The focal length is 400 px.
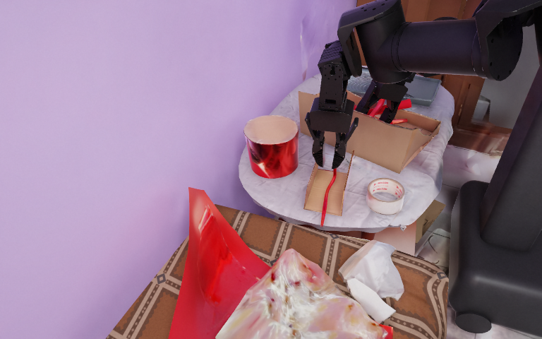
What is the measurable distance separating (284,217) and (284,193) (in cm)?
6.7

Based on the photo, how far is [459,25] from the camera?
1.757 feet

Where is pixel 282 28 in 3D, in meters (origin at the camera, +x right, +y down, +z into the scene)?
(0.036, -0.439, 1.246)

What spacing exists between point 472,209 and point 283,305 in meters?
0.904

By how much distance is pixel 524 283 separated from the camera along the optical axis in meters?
1.106

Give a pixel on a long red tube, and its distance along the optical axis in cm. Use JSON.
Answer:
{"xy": [324, 215], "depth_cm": 92.3}

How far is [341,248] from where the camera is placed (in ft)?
2.851

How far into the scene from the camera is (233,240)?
0.878m

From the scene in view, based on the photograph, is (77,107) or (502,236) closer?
(77,107)

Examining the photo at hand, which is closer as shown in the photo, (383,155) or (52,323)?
(52,323)

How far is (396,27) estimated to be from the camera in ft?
2.024

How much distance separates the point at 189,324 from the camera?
68.9 centimetres

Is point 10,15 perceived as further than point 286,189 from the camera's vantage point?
No

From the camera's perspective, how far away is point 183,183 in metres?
0.991

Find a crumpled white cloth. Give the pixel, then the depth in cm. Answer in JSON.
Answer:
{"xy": [384, 283], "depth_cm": 79.2}

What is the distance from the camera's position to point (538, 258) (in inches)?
45.90

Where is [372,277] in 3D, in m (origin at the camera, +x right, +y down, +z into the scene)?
(0.205, 0.218, 0.802)

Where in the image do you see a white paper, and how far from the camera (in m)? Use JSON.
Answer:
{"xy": [358, 289], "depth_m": 0.777}

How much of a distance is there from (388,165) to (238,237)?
0.440 meters

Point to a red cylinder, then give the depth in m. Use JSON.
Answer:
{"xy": [264, 151], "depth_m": 0.992}

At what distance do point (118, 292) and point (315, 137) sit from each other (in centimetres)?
54.6

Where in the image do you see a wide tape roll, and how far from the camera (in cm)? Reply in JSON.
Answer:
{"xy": [389, 185], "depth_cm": 97.2}
